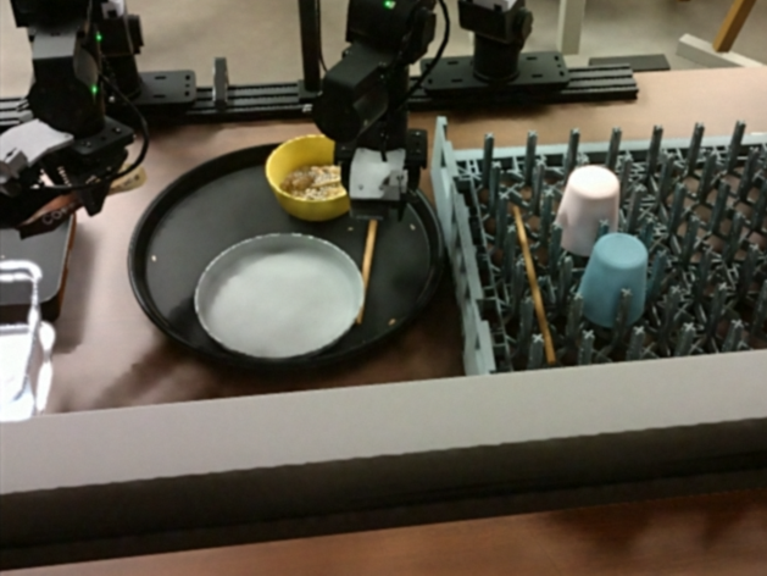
Q: What's the minimum gripper opening that fits around the light grey plate at (323, 289)?
A: Approx. 0.19m
Q: depth of the wrapper at (61, 210)
A: Approx. 1.16m
Q: How long would a straight line from the wrapper at (61, 210) to the wooden chopstick at (537, 302) be?
A: Approx. 0.51m
Q: What's the distance to the light grey plate at (323, 289) from the camera position?
A: Approx. 1.29m
